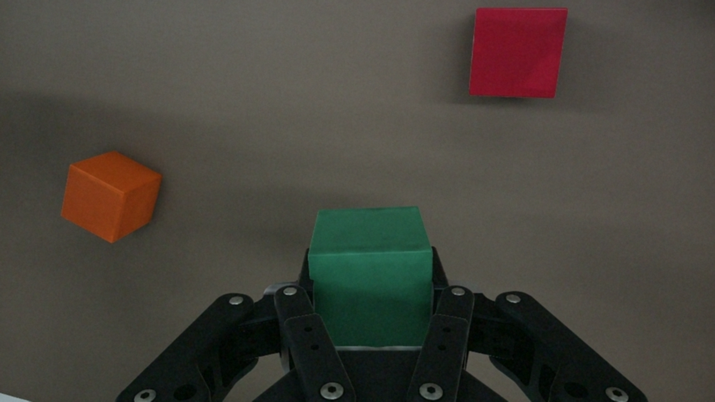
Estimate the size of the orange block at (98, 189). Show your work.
Actual size ≈ 7.4 cm
Endpoints: (68, 173), (151, 216)
Size in the image = √((151 − 68)² + (216 − 173)²) = 93 px
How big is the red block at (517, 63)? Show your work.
Actual size ≈ 4.8 cm
Endpoints: (516, 96), (520, 7)
Size in the image = √((520 − 516)² + (96 − 7)²) = 89 px
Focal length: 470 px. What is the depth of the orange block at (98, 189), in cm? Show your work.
Distance = focal length × actual size / size in the image = 470 × 7.4 / 93 = 37.4 cm
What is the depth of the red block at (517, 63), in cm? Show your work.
Distance = focal length × actual size / size in the image = 470 × 4.8 / 89 = 25.3 cm
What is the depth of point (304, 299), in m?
0.166
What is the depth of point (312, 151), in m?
0.364
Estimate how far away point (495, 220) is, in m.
0.349
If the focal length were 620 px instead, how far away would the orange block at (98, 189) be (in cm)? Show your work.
Distance = focal length × actual size / size in the image = 620 × 7.4 / 93 = 49.3 cm
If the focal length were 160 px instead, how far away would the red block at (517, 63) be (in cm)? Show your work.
Distance = focal length × actual size / size in the image = 160 × 4.8 / 89 = 8.6 cm
